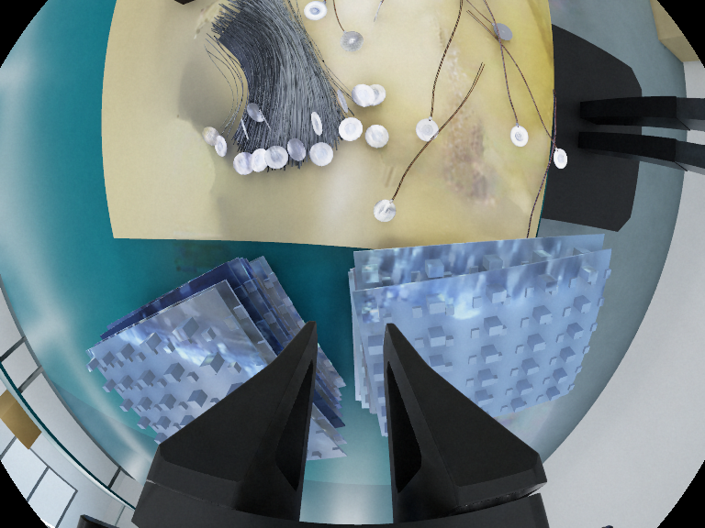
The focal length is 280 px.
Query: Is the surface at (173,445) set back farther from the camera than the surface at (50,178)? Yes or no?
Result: No
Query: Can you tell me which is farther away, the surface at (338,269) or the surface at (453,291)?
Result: The surface at (338,269)
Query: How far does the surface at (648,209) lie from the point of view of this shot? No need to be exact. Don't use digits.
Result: Eighty-one centimetres
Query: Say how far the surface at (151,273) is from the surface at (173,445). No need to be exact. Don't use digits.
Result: Twenty-six centimetres
